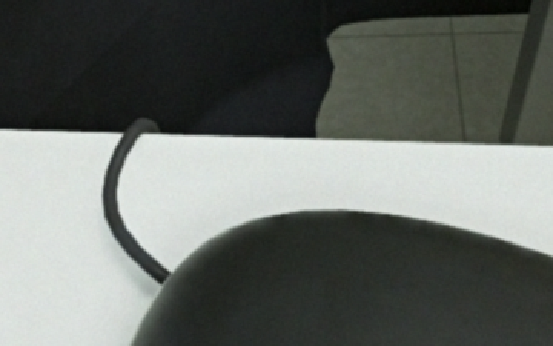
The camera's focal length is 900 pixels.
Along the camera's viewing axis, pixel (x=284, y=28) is 115 centimetres out.
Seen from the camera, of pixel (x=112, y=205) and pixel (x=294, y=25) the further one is pixel (x=294, y=25).
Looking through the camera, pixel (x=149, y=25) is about 96 centimetres away.
